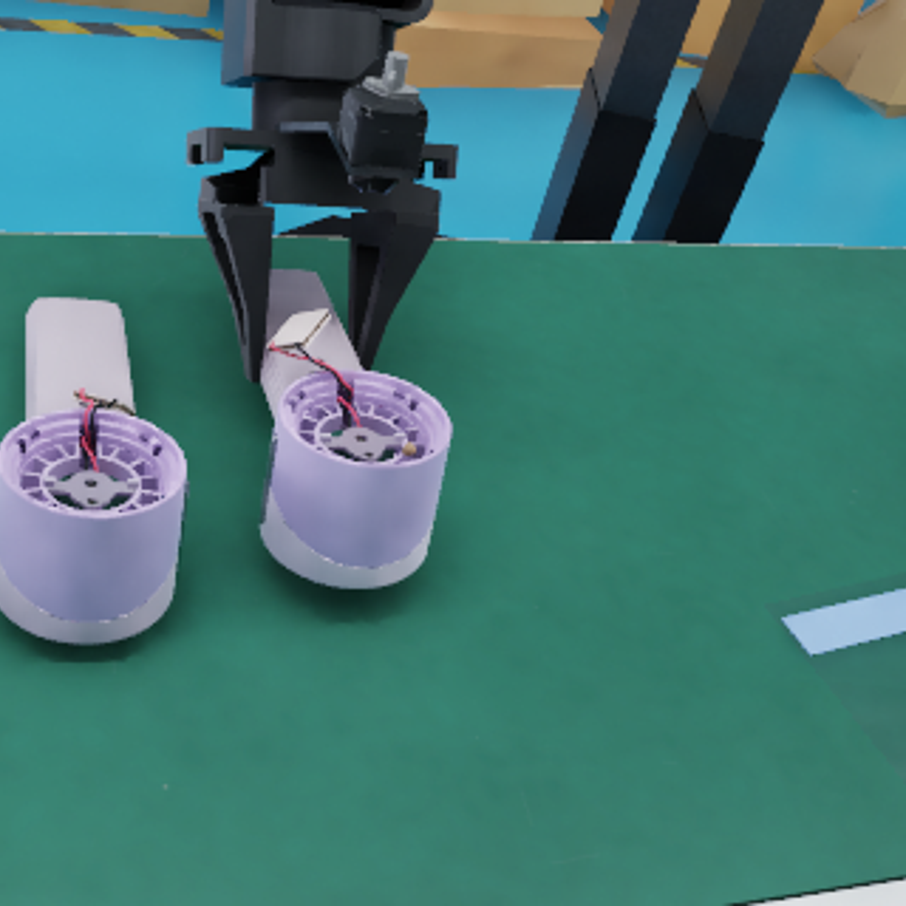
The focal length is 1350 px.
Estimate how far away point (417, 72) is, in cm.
239.6
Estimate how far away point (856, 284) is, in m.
0.778
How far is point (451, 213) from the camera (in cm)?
211.3
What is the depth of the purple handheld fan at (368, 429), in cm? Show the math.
Physical size ≈ 6.5 cm
Edge pixels: (274, 428), (449, 431)
Size in the image = √((449 − 274)² + (431 − 428)²) = 175 px
Distance = focal length × physical size / size in the image = 1350 × 6.5 / 175 = 50.1 cm
